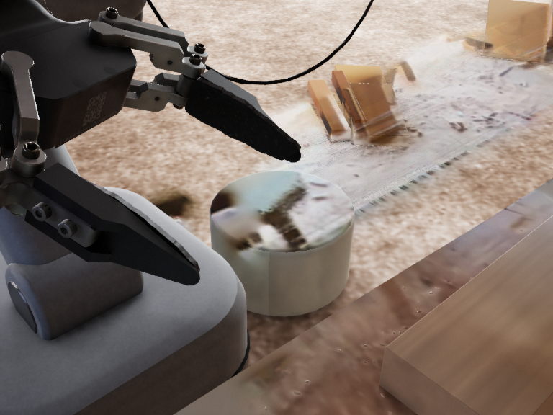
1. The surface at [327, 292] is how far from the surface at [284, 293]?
0.12 m.
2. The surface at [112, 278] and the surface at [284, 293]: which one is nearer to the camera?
The surface at [112, 278].
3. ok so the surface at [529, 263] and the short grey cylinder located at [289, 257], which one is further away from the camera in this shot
The short grey cylinder located at [289, 257].
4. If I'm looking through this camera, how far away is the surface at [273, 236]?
1.37 m.
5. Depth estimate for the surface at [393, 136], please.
2.12 m.
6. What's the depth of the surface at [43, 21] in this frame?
0.26 m.
